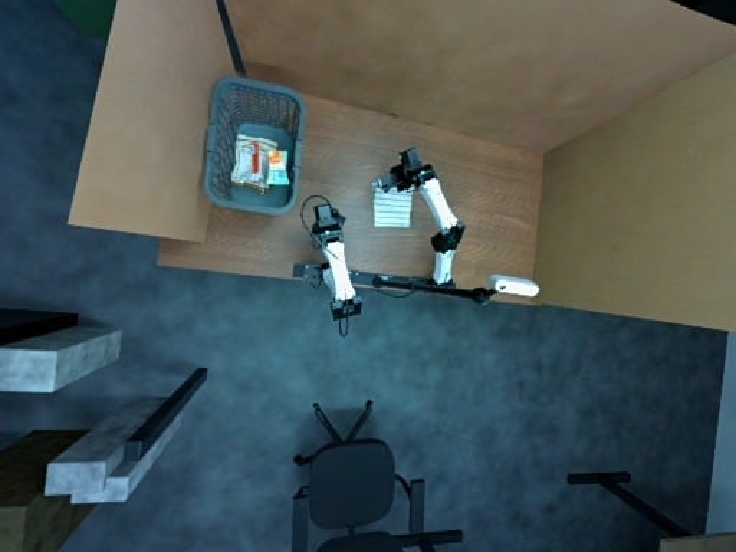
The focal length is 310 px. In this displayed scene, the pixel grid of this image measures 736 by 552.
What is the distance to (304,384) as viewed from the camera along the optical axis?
6.879 feet

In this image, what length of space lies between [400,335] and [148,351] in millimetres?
1615

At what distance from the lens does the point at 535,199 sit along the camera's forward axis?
161.0cm

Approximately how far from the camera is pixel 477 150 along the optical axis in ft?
5.014

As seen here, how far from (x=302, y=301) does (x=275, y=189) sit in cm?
95.4

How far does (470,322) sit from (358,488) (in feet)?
4.417

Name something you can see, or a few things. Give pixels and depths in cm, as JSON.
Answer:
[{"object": "grey plastic basket", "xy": [285, 199], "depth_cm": 130.2}]

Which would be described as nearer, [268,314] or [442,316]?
[268,314]

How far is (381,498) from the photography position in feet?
5.693

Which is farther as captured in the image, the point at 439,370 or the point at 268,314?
the point at 439,370

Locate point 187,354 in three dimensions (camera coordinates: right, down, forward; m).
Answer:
(-1.130, 0.491, 1.930)

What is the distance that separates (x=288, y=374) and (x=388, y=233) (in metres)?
1.242

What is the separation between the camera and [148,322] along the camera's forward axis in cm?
187.8

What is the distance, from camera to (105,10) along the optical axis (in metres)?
1.573

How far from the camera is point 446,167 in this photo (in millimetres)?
1493

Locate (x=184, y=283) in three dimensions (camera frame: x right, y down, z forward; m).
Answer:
(-1.140, 0.049, 1.917)

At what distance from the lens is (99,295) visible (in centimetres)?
181.7

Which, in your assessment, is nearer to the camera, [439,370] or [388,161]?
[388,161]
